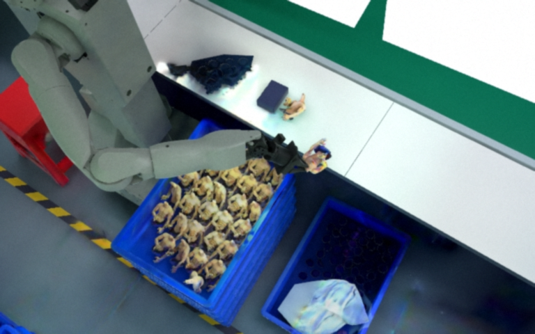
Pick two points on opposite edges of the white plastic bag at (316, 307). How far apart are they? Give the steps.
Actual size: about 36.1 cm
Endpoints: (281, 314), (362, 300)
Apparent size = sqrt((362 - 281)^2 + (314 - 300)^2) = 82 px
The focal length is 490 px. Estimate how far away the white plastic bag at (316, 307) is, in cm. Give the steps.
Depth = focal length * actual size / apparent size = 490 * 36.1 / 82 = 215.7 cm
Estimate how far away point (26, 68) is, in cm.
142.5
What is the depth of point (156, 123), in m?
2.125
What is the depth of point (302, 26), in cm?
198.3
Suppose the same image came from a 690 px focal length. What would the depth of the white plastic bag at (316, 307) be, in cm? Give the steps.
Depth = focal length * actual size / apparent size = 690 * 36.1 / 82 = 303.8 cm
